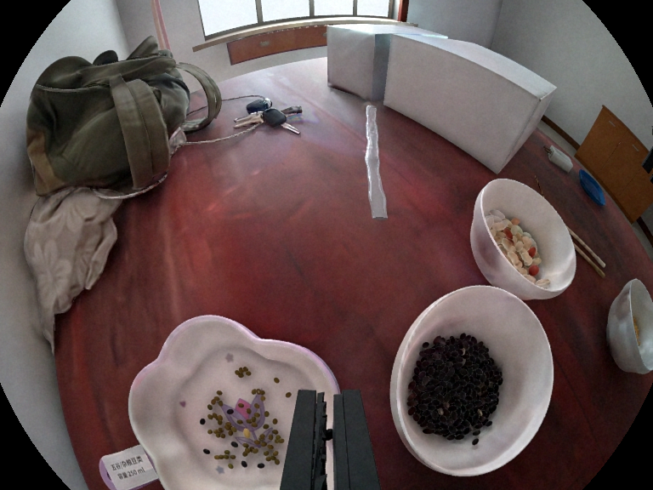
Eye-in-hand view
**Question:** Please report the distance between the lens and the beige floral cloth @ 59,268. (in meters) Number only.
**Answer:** 0.157

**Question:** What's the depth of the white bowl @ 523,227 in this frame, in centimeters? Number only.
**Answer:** 20.7

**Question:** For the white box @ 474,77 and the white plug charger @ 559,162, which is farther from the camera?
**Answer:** white plug charger

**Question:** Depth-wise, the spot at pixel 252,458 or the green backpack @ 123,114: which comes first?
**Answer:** spot at pixel 252,458

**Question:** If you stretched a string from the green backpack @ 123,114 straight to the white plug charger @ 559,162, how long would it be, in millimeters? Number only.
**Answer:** 704

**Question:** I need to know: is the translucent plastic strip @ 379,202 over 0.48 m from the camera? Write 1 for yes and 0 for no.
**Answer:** 0

